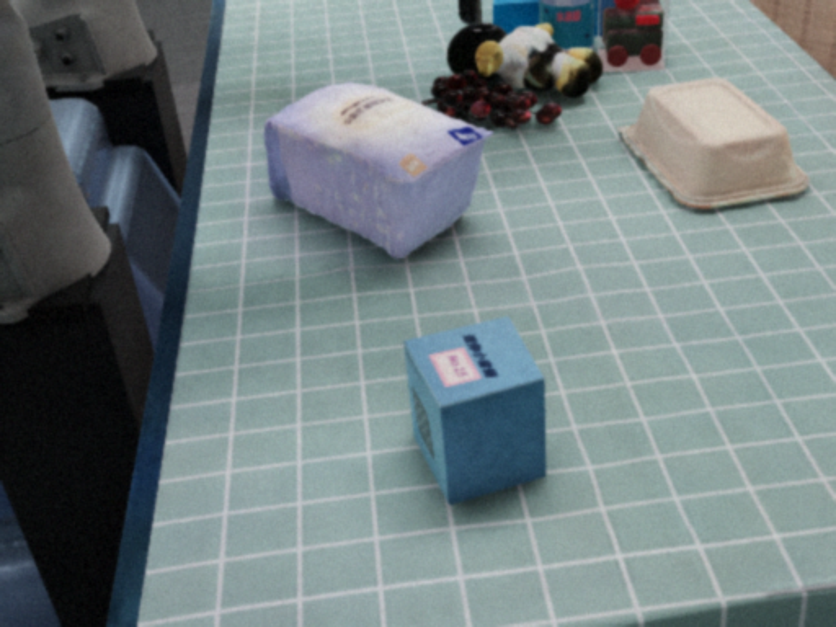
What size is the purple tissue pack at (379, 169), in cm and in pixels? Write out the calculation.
True size ≈ 20.5 cm
Opposite edges: (264, 124), (470, 205)
Apparent size = sqrt((470 - 264)^2 + (205 - 124)^2) = 221 px
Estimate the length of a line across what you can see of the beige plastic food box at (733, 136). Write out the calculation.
True size ≈ 14.0 cm
Opposite edges: (640, 152), (785, 128)
Apparent size = sqrt((785 - 640)^2 + (152 - 128)^2) = 147 px
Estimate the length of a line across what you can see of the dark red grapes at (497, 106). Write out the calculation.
True size ≈ 13.5 cm
Opposite edges: (433, 83), (548, 125)
Apparent size = sqrt((548 - 433)^2 + (125 - 83)^2) = 122 px
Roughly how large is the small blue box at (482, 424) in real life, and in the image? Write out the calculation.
True size ≈ 10.8 cm
Opposite edges: (460, 327), (498, 489)
Apparent size = sqrt((498 - 460)^2 + (489 - 327)^2) = 166 px
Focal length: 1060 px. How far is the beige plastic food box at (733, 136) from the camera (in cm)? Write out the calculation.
Distance from the camera = focal length * true size / apparent size = 1060 * 14.0 / 147 = 101.0 cm
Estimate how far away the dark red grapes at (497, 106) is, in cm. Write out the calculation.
Distance from the camera = focal length * true size / apparent size = 1060 * 13.5 / 122 = 117.3 cm
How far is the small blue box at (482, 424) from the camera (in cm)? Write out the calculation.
Distance from the camera = focal length * true size / apparent size = 1060 * 10.8 / 166 = 69.0 cm
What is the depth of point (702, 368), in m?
0.776
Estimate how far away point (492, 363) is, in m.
0.665
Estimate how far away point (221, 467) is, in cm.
72.6
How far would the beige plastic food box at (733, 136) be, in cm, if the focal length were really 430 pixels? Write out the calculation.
Distance from the camera = focal length * true size / apparent size = 430 * 14.0 / 147 = 41.0 cm
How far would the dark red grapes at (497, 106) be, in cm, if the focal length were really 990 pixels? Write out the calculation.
Distance from the camera = focal length * true size / apparent size = 990 * 13.5 / 122 = 109.5 cm
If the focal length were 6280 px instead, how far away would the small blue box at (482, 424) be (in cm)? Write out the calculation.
Distance from the camera = focal length * true size / apparent size = 6280 * 10.8 / 166 = 408.6 cm
